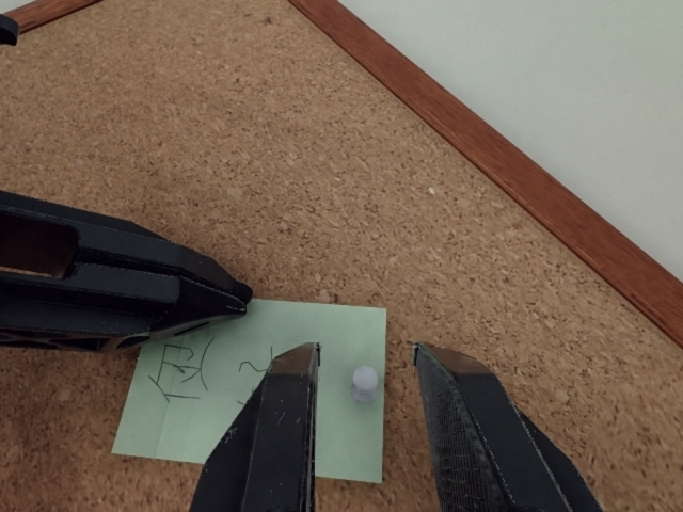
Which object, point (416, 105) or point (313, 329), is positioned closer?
point (313, 329)

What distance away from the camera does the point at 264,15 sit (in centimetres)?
21.5

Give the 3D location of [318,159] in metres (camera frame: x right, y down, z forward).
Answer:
(-0.009, -0.039, 0.175)

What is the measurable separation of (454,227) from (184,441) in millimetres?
114

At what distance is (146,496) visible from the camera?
11.9 cm

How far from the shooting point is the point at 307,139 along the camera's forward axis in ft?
0.589

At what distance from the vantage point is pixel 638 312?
14.9 centimetres

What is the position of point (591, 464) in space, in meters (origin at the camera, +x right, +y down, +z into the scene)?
(0.070, 0.058, 0.127)

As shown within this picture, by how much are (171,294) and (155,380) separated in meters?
0.035

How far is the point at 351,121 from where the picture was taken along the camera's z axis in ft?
0.605

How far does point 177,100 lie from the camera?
0.188 meters

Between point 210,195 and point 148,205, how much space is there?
0.078 ft

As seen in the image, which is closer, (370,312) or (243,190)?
(370,312)

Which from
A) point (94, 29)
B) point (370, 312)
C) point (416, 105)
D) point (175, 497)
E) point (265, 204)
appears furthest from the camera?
point (94, 29)

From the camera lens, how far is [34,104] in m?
0.186

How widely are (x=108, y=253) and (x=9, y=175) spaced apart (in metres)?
0.104

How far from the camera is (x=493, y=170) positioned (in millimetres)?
172

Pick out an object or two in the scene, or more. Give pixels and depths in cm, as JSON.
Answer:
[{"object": "white pushpin", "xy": [360, 393], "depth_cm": 12.9}]
